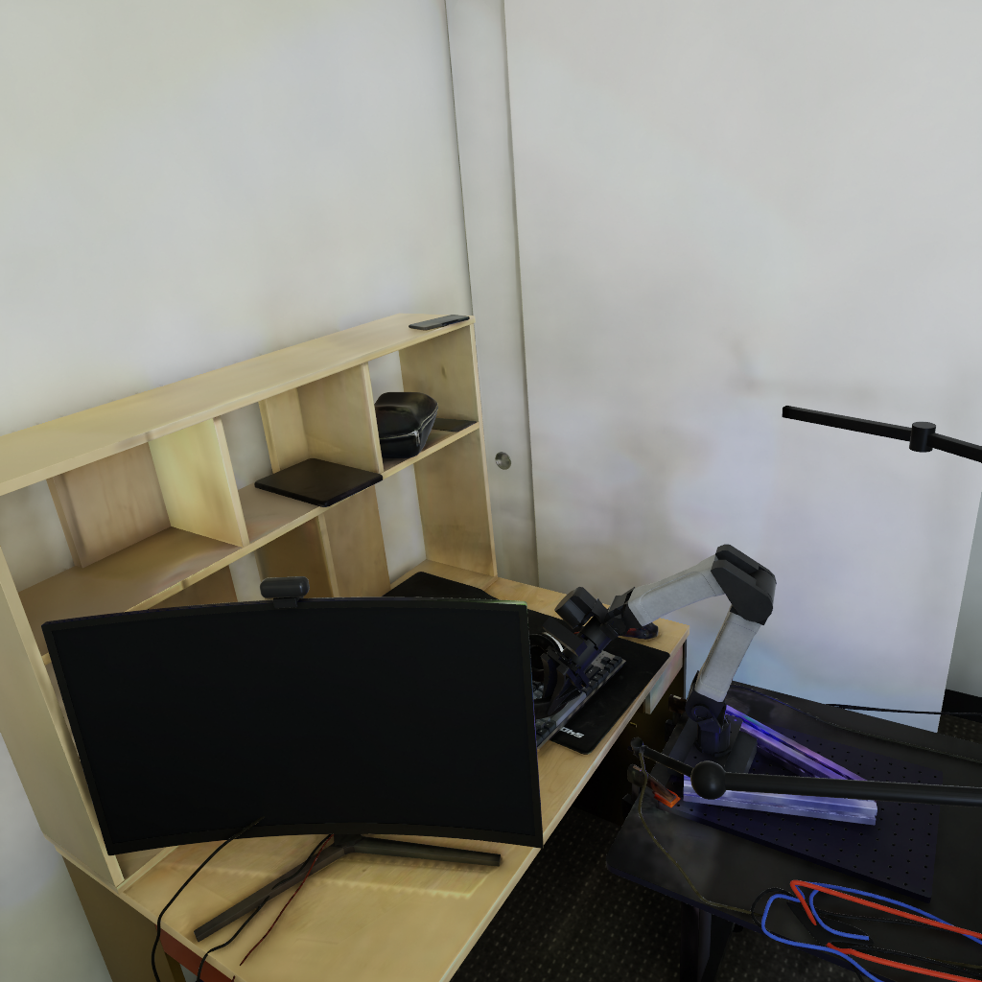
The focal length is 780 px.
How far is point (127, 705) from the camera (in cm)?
122.3
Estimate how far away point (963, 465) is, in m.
1.80
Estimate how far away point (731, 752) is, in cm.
153.5
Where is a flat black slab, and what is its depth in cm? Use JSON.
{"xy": [312, 474], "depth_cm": 178.0}
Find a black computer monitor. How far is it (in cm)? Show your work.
Location: (171, 749)
Endpoints: (73, 737), (534, 714)
Apparent size = sqrt((534 - 73)^2 + (737 - 714)^2) = 462 px
Actual size ≈ 72.6 cm
Depth = focal length * actual size / apparent size = 780 * 72.6 / 462 = 122.6 cm
